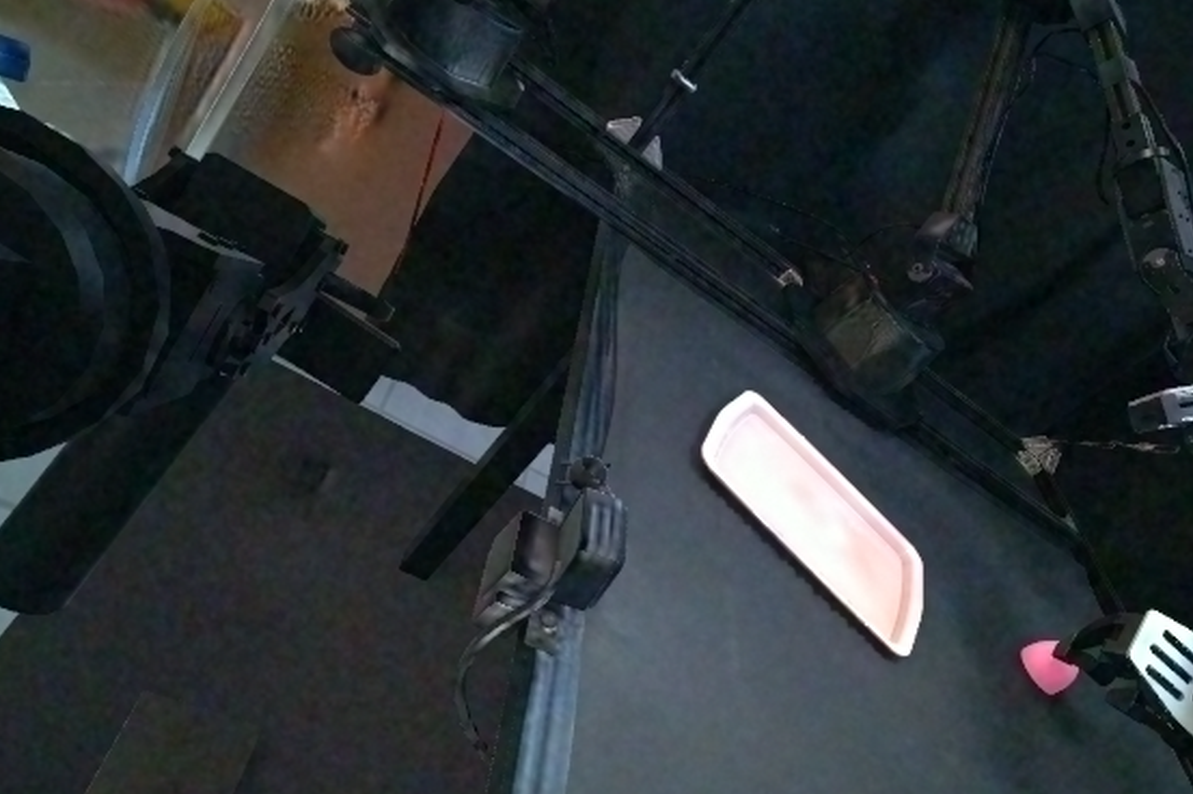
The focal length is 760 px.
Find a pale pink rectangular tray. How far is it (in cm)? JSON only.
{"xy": [838, 516], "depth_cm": 64.2}
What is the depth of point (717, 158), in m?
0.925
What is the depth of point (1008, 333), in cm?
102.8
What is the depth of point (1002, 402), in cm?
111.1
